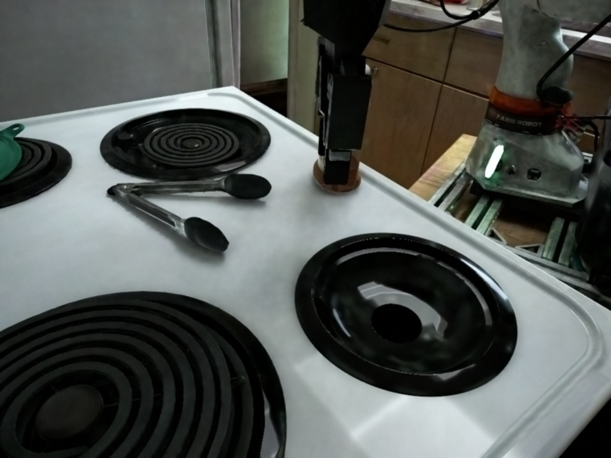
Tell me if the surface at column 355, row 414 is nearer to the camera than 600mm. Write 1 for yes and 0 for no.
1
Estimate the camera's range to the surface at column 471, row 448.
266mm
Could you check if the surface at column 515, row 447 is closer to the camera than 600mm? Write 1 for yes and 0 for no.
1
